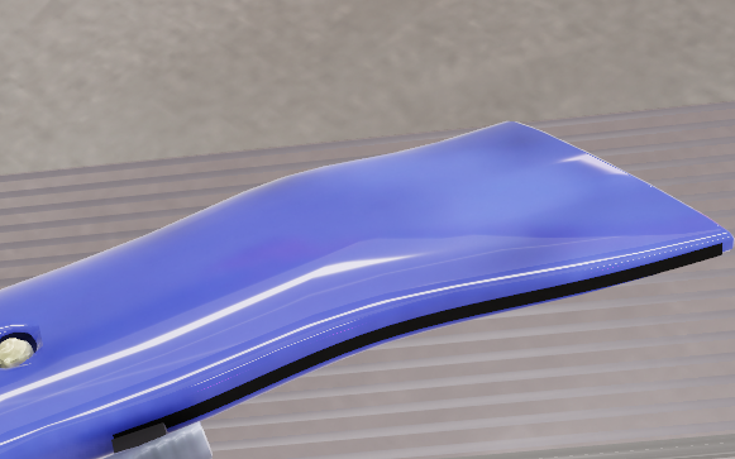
What distance is there between pixel (211, 409) and pixel (120, 291) (centimetres)? Approximately 1.8 cm
Please determine how far apart pixel (299, 182) and pixel (559, 173) are. (in centimetres) Approximately 3.2 cm
Say the depth of pixel (666, 247). (in centimetres) Approximately 17.3 cm
Let me know the depth of pixel (130, 458). (in centimetres) Approximately 16.3 cm
